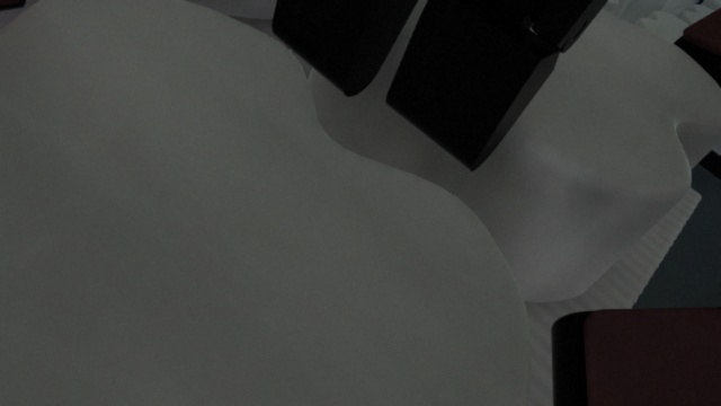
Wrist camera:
[request] For this image, determine the depth of point (443, 67).
[reply] 0.118 m
[request] What's the distance to point (237, 253) from the camera position?
[reply] 0.086 m
[request] What distance is point (248, 74) from the camera at?
[reply] 0.115 m
[request] Does point (415, 150) fall at a range of less than 0.08 m from the camera? Return a boolean.
[reply] false
[request] Work out which of point (544, 176) and point (491, 325) is closer to the camera.
[reply] point (491, 325)
